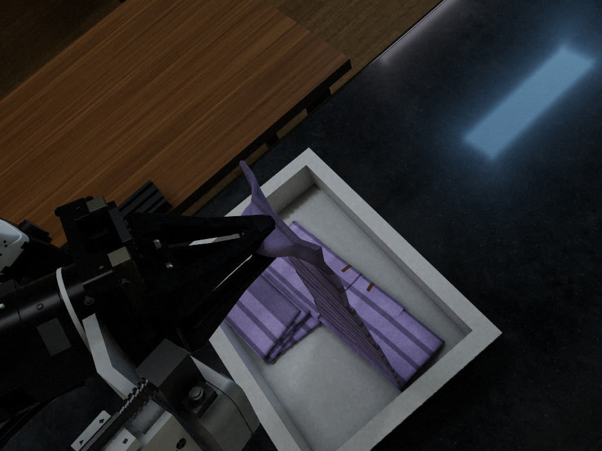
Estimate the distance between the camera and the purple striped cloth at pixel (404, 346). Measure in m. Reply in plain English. Relative to the camera, the purple striped cloth at pixel (404, 346) sits at a depth of 0.561m.
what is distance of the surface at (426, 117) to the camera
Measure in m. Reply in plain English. The surface at (426, 117) has a depth from the camera of 0.720m.
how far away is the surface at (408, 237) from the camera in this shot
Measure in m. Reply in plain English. In camera coordinates, the surface at (408, 237) has a depth of 0.645m.
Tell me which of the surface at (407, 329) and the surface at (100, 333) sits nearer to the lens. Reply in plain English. Between the surface at (407, 329) and the surface at (100, 333), the lens is nearest to the surface at (100, 333).
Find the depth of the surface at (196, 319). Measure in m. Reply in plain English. The surface at (196, 319) sits 0.239m from the camera.
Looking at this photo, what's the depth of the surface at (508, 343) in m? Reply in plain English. The surface at (508, 343) appears at a camera distance of 0.553m.
